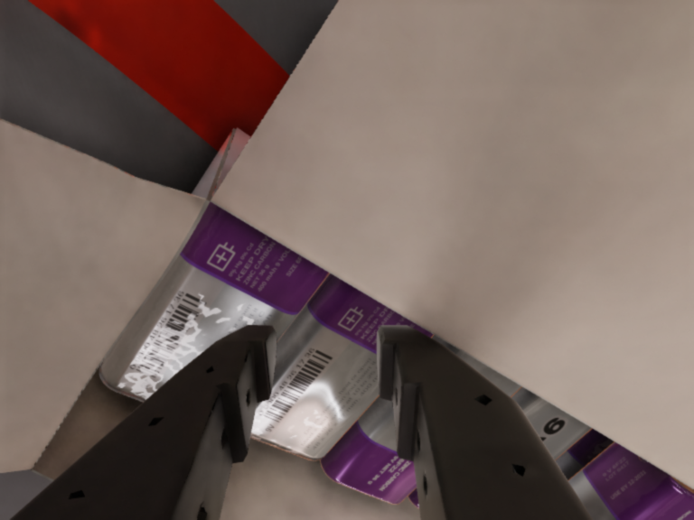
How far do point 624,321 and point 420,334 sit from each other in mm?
27

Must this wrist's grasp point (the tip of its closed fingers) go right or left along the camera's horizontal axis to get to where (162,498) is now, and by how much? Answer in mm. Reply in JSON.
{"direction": "left", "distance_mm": 21}

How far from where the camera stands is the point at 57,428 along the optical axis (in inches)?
2.58

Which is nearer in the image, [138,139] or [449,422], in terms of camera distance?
[449,422]

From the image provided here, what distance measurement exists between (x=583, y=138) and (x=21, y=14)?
0.084m

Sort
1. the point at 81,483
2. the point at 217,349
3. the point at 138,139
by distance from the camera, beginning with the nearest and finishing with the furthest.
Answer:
the point at 81,483 < the point at 217,349 < the point at 138,139

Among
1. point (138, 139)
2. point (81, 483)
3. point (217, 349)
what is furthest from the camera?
point (138, 139)

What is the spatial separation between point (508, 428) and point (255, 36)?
7.2cm

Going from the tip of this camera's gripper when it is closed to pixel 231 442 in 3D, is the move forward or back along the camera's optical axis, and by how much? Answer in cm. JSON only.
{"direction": "back", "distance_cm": 1.7}

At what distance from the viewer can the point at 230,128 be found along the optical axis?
85 mm

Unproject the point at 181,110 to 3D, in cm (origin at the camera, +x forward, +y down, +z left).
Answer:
(8.3, -2.6, 2.9)

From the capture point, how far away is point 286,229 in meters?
0.055

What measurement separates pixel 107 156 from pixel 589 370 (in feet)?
0.291

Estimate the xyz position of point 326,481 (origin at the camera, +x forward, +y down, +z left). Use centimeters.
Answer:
(10.9, 5.2, 0.5)

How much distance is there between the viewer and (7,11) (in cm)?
7.3

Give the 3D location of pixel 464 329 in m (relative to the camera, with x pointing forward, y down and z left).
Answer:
(0.065, 0.010, -0.016)

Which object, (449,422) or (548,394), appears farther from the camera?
(548,394)

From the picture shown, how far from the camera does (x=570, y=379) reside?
0.072 metres

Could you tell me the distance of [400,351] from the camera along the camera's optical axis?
0.210ft

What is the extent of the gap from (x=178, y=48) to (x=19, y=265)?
4.7cm

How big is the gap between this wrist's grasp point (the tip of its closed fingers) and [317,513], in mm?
50

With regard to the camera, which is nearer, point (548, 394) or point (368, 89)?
point (368, 89)

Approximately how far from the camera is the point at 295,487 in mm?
102

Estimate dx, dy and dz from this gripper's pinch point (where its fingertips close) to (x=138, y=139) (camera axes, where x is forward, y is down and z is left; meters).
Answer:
(0.007, -0.034, 0.042)

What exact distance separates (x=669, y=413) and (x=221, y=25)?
98mm

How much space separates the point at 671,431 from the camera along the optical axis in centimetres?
8.1

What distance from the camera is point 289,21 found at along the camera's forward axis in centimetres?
8.0
